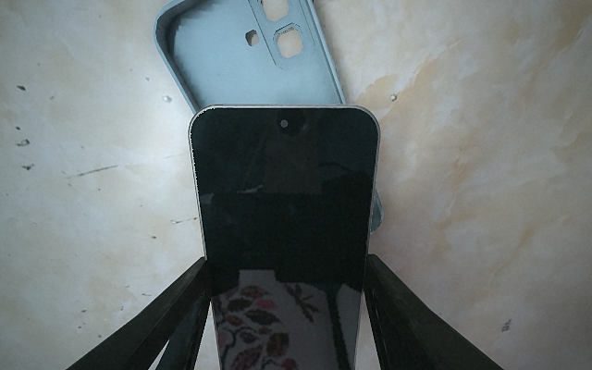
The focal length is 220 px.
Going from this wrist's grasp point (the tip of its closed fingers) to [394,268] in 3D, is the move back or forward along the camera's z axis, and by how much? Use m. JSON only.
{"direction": "forward", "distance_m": 0.055}

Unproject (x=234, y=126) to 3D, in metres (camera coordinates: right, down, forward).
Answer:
(-0.022, -0.021, 0.079)

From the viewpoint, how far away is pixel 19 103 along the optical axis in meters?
0.120

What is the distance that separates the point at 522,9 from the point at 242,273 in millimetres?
188

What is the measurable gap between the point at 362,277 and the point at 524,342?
0.665ft

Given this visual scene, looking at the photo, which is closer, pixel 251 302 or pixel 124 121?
pixel 251 302

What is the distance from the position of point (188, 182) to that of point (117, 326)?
13.6 cm

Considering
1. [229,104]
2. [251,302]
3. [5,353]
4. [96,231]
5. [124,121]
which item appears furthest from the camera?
[5,353]

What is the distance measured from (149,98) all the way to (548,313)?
1.052 ft

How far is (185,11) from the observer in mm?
104

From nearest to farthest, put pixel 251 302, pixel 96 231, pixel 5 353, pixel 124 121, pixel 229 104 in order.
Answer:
pixel 229 104 < pixel 251 302 < pixel 124 121 < pixel 96 231 < pixel 5 353

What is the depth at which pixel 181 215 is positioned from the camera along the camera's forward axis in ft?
0.463

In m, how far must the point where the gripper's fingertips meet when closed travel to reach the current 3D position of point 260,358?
0.053

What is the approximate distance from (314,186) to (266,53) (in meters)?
0.075

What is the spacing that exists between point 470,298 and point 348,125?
7.07 inches

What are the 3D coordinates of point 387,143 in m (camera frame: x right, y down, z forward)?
(0.054, -0.024, 0.129)

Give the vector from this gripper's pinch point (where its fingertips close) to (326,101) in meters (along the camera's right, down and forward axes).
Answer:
(0.021, -0.084, 0.017)

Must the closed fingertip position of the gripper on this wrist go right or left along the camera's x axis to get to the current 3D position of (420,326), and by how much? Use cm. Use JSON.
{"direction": "right", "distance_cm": 3.8}

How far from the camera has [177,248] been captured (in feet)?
0.488

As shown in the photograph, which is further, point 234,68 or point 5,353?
point 5,353

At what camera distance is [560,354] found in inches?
7.34

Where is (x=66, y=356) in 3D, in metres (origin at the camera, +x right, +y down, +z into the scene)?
(-0.188, 0.140, 0.178)

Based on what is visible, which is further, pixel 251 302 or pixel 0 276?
pixel 0 276

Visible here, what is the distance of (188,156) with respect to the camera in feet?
0.426

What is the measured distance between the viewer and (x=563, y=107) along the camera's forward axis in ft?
0.409

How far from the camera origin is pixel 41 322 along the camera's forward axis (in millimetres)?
167

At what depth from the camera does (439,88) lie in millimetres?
120
